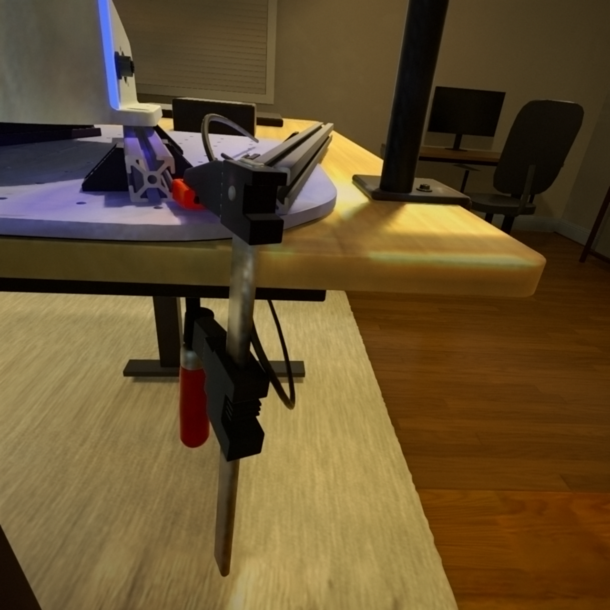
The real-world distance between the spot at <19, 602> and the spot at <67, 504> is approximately 23.7 inches.
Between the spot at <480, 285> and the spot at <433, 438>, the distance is 49.4 inches.
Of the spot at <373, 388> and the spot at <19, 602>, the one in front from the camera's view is the spot at <19, 602>.
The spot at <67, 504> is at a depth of 39.8 inches.
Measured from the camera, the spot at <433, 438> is 52.5 inches away.
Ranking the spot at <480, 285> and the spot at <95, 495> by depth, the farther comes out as the spot at <95, 495>.
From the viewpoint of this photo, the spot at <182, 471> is 44.4 inches away.
